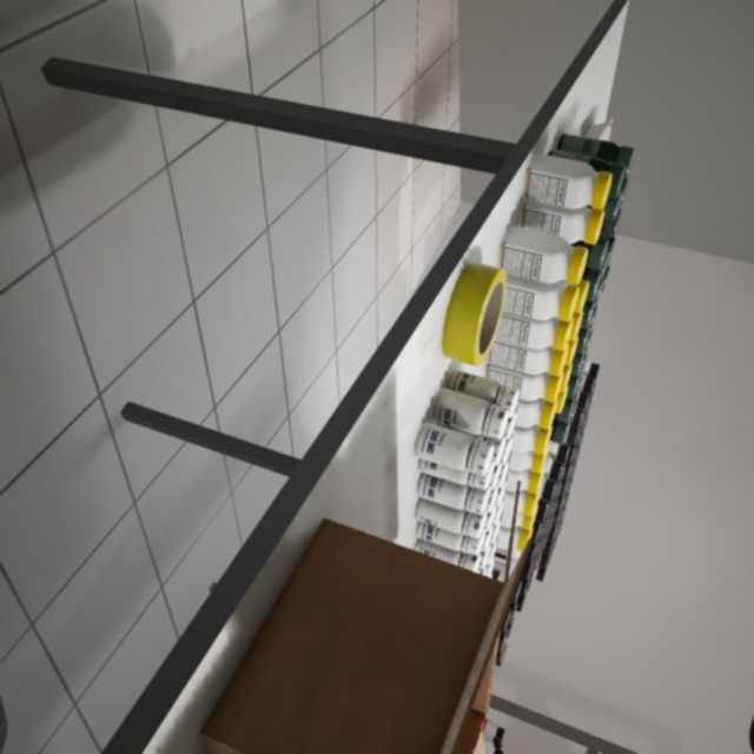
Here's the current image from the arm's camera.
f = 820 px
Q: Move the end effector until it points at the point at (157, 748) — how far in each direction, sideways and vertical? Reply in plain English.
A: Jog 13.3 centimeters left and 31.8 centimeters down.
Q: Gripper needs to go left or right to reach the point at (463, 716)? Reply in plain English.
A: Easy: right.
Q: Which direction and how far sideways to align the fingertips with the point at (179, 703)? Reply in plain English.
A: It's 12.3 centimeters left.
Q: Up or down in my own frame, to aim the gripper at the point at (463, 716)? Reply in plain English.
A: Go down.
